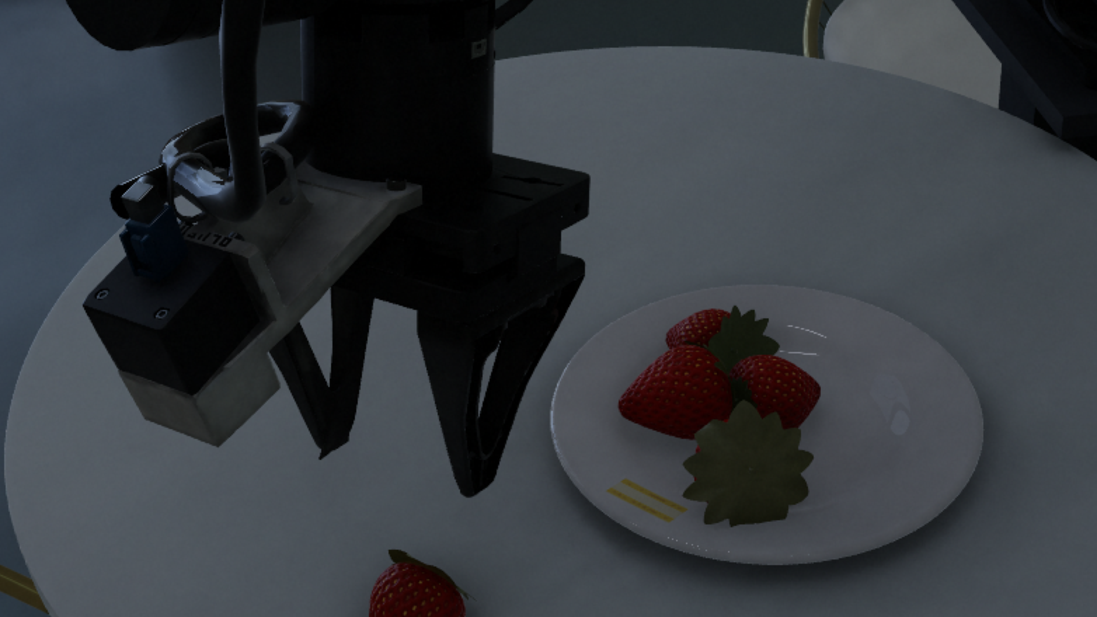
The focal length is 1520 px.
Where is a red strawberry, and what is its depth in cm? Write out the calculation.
Position in the image: (725, 469)
Edges: (741, 524), (754, 406)
Apparent size = √((754 − 741)² + (524 − 406)²) = 119 px
Real size ≈ 4.1 cm
Depth = focal length × real size ÷ apparent size = 1520 × 4.1 ÷ 119 = 52.4 cm
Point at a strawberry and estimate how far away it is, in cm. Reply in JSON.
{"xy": [410, 600], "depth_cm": 49.4}
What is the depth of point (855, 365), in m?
0.595
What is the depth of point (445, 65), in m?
0.424
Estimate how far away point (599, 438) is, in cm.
57.2
